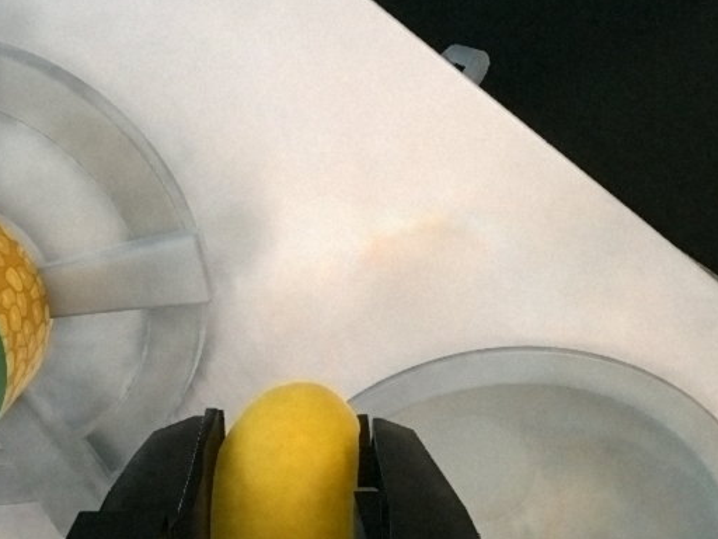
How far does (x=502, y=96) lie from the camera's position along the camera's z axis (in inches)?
26.54

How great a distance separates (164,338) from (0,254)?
48 mm

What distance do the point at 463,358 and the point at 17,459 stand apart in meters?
0.122

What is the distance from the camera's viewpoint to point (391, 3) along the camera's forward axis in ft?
2.122

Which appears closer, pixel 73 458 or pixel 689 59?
pixel 73 458

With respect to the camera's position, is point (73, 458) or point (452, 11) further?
point (452, 11)

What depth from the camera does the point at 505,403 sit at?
0.279 metres

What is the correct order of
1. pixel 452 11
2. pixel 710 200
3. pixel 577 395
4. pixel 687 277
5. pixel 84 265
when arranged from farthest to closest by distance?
1. pixel 710 200
2. pixel 452 11
3. pixel 577 395
4. pixel 687 277
5. pixel 84 265

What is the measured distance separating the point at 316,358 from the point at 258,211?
4.5 cm

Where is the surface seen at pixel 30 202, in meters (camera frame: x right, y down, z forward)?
(-0.085, -0.017, 0.193)

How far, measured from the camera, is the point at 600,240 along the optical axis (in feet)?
0.668

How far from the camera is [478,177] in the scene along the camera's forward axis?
0.647 ft

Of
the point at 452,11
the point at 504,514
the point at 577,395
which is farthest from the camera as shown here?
the point at 452,11

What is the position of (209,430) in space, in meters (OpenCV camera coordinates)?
(-0.028, 0.030, 0.138)

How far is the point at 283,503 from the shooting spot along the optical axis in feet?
0.434

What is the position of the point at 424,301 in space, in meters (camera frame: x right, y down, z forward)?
(0.018, 0.009, 0.208)

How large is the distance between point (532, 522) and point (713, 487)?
0.082m

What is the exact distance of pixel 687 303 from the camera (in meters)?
0.210

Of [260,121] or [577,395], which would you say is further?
[577,395]

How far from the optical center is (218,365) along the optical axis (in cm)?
21.2

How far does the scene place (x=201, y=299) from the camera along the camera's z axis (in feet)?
0.592

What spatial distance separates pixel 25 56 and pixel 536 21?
55.1 cm

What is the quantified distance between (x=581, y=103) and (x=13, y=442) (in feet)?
1.945
